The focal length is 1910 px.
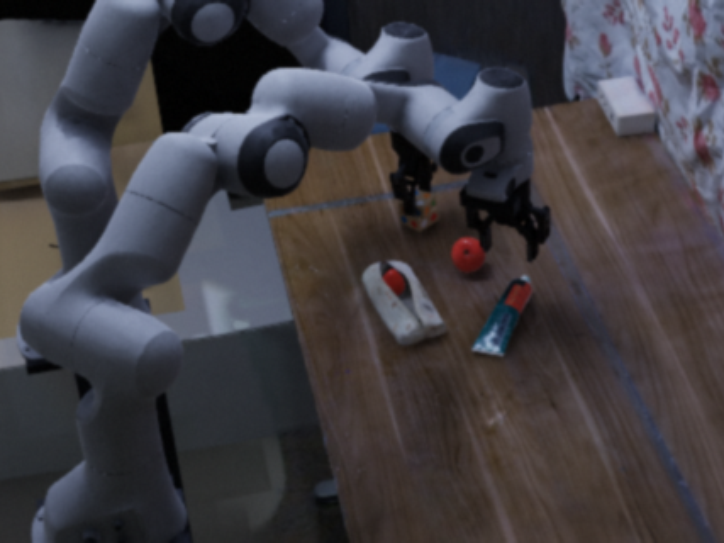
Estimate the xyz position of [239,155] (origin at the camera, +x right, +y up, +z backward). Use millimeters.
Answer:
(-165, 157, -2570)

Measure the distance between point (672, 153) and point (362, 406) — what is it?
88.1cm

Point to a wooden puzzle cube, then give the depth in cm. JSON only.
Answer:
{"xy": [426, 207], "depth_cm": 328.9}

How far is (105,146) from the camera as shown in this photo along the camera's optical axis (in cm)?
293.9

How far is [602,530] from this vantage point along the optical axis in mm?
2675

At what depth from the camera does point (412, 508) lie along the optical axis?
2744mm

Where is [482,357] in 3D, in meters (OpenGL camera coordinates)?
(0.190, -0.135, -3.018)

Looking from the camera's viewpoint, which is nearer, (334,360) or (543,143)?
(334,360)

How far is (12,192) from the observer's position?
4.616m

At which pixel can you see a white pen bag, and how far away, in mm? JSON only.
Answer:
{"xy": [424, 319], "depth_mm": 3062}

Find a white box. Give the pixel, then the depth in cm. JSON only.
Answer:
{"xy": [626, 112], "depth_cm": 350.2}

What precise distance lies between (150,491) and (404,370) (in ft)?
1.716

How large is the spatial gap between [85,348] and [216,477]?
66.53 inches

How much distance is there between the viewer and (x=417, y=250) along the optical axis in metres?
3.276

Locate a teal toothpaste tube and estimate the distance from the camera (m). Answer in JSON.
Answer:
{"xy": [501, 314], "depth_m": 3.055}

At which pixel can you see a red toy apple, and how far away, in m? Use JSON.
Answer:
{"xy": [468, 253], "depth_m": 3.182}

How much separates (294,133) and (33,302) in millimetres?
421

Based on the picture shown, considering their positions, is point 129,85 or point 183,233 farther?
point 129,85

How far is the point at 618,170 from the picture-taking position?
3430 mm

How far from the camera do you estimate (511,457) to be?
2.817 metres

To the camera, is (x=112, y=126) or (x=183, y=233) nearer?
(x=183, y=233)

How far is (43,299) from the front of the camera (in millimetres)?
2565
